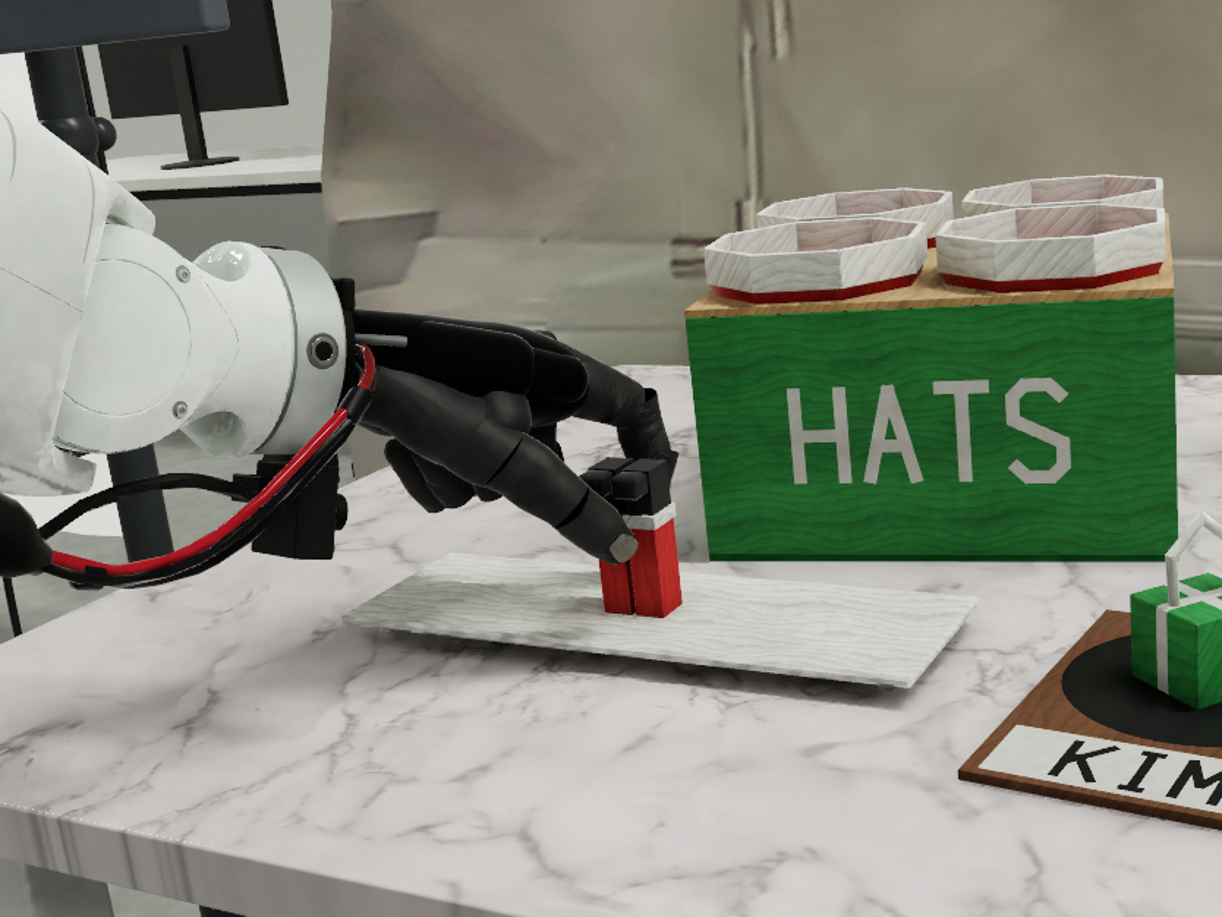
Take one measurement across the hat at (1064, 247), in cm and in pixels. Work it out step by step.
True size ~ 10.3 cm
Edges: (936, 253), (1164, 243)
Size in pixels = sqrt((1164 - 936)**2 + (253 - 243)**2) = 228 px
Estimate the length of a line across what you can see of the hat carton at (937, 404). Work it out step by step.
True size ~ 22.3 cm
Edges: (696, 423), (1174, 386)
Size in pixels = sqrt((1174 - 696)**2 + (423 - 386)**2) = 479 px
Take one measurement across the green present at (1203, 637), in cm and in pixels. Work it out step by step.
True size ~ 7.1 cm
Edges: (1203, 512), (1203, 707)
Size in pixels = 707 - 512 = 195 px
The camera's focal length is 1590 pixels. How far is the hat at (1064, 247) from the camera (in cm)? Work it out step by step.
Distance from the camera = focal length * true size / size in pixels = 1590 * 10.3 / 228 = 71.8 cm
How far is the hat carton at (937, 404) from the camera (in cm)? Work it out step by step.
Distance from the camera = focal length * true size / size in pixels = 1590 * 22.3 / 479 = 74.0 cm
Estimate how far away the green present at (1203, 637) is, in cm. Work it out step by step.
Distance from the camera = focal length * true size / size in pixels = 1590 * 7.1 / 195 = 57.9 cm
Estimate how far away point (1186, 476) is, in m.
0.850
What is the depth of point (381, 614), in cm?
73.0
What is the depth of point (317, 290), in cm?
59.4
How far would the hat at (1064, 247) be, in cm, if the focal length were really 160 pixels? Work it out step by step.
Distance from the camera = focal length * true size / size in pixels = 160 * 10.3 / 228 = 7.2 cm
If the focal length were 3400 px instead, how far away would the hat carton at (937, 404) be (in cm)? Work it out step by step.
Distance from the camera = focal length * true size / size in pixels = 3400 * 22.3 / 479 = 158.3 cm
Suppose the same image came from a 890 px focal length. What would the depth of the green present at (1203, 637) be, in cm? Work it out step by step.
Distance from the camera = focal length * true size / size in pixels = 890 * 7.1 / 195 = 32.4 cm
